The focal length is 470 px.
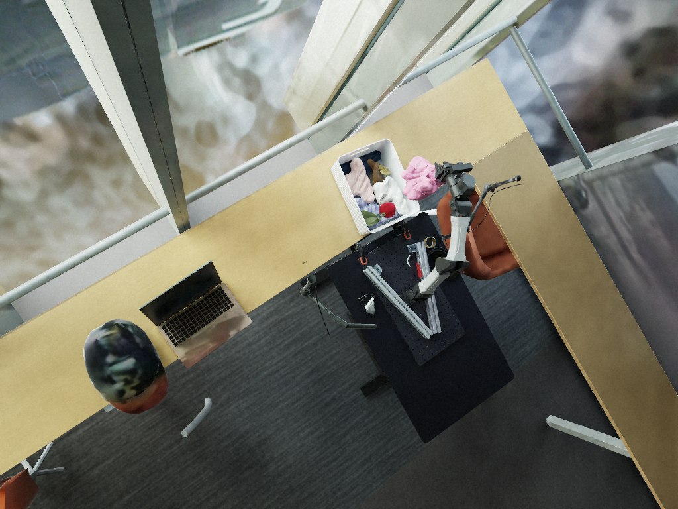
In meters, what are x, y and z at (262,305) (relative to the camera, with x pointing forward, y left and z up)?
(2.865, 0.471, -0.316)

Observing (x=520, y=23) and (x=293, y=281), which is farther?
(x=520, y=23)

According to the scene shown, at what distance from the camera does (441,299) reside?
7.724 feet

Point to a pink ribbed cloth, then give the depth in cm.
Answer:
(362, 185), 222.6 cm

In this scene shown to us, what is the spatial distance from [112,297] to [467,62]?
241.1 centimetres

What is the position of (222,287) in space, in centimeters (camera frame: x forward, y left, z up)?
(206.7, 51.9, -14.5)

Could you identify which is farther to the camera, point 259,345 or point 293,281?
point 259,345

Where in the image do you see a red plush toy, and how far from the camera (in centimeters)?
(389, 209), 220.8 centimeters

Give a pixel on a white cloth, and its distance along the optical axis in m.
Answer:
(383, 186), 2.244 m

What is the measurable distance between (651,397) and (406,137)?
207.8cm

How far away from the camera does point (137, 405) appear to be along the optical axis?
185.6 cm

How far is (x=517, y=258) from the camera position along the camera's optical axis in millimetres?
2542

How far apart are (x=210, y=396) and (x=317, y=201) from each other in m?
1.37

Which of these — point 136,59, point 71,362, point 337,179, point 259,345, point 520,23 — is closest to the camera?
point 136,59

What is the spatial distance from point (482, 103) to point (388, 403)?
1923 mm

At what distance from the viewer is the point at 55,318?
1886 millimetres

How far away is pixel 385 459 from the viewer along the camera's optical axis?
3.01 metres

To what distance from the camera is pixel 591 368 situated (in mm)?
2609

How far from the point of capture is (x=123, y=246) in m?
2.64

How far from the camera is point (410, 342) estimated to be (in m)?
2.29

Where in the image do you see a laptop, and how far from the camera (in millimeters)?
(213, 329), 2043 millimeters
